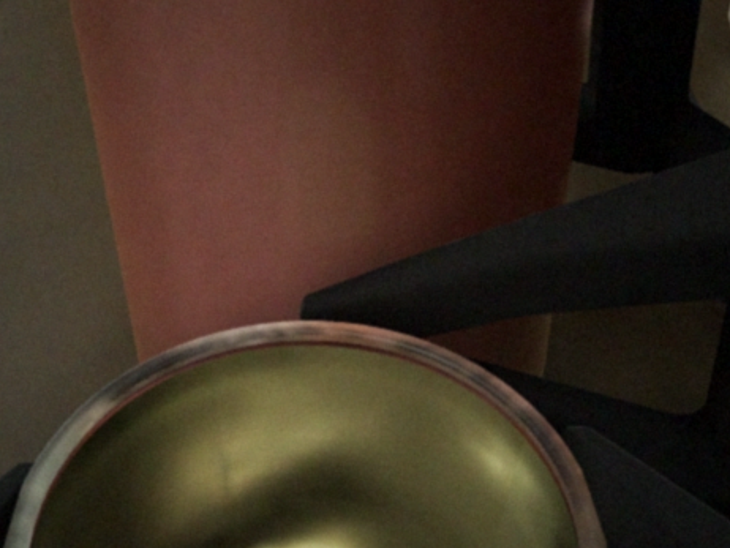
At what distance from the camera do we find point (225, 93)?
114 mm

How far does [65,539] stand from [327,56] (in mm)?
66

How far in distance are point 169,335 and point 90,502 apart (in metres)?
0.04

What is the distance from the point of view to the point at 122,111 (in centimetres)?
12.6

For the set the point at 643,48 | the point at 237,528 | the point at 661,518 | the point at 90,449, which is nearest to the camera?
the point at 661,518

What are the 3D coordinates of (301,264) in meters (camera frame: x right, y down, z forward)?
(-0.009, -0.001, 0.128)

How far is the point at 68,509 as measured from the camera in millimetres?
106

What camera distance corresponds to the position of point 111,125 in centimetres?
13.1

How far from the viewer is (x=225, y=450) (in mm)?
128

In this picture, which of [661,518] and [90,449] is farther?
[90,449]

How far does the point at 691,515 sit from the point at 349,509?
0.06m

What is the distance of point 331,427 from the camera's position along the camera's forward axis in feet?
0.43

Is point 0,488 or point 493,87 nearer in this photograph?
point 0,488

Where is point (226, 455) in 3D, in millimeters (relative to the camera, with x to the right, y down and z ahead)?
(-20, 26, 129)

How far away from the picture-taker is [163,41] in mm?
113

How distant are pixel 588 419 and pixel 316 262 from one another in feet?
0.15

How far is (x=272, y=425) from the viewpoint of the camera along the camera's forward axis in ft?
0.42

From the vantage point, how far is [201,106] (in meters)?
0.12

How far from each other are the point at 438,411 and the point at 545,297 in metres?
0.02

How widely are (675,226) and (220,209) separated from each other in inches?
2.33

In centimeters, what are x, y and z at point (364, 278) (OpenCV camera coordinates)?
(0.0, 0.1, 12.7)

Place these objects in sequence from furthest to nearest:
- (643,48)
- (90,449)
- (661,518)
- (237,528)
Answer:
1. (643,48)
2. (237,528)
3. (90,449)
4. (661,518)
